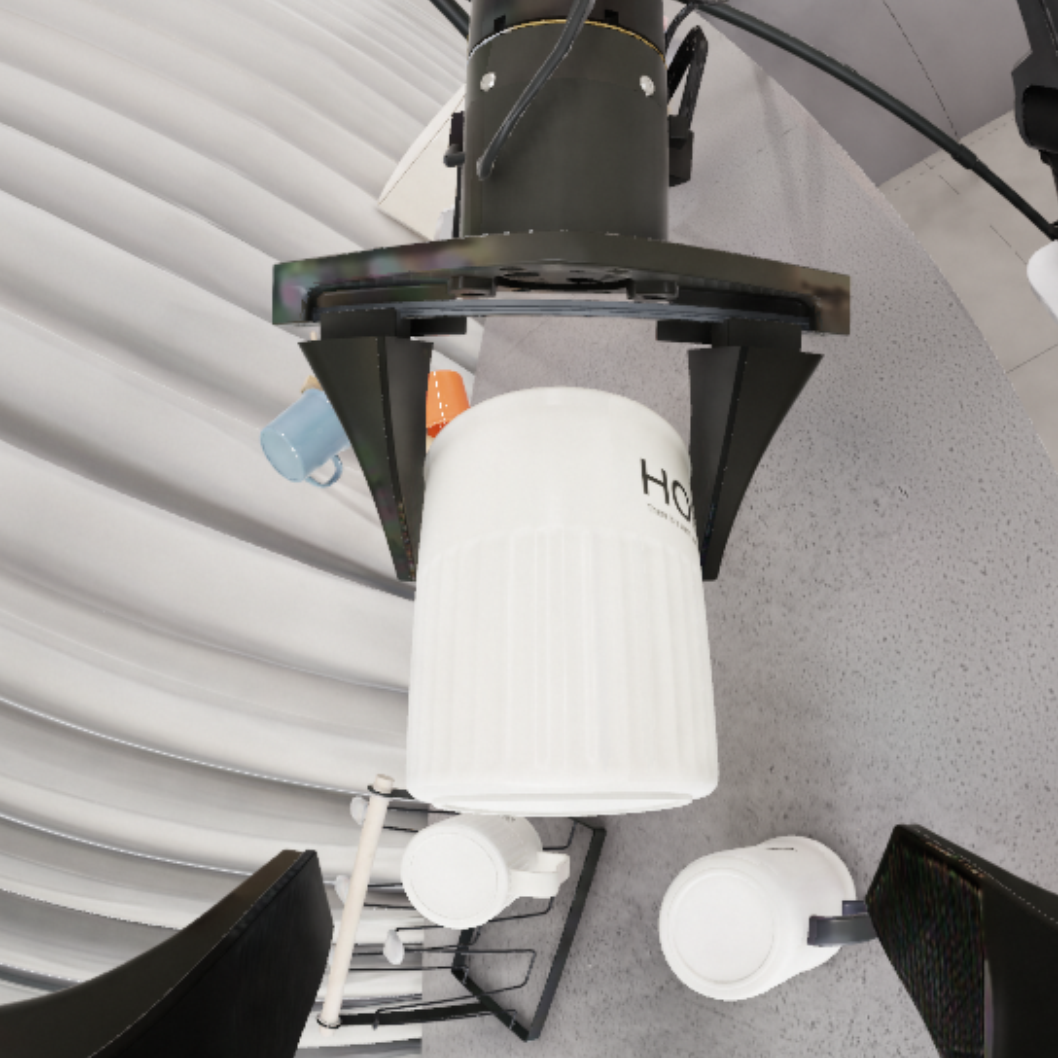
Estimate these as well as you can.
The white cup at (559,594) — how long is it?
roughly 105 mm

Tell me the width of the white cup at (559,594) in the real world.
roughly 69 mm

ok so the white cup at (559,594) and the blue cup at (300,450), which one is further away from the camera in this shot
the blue cup

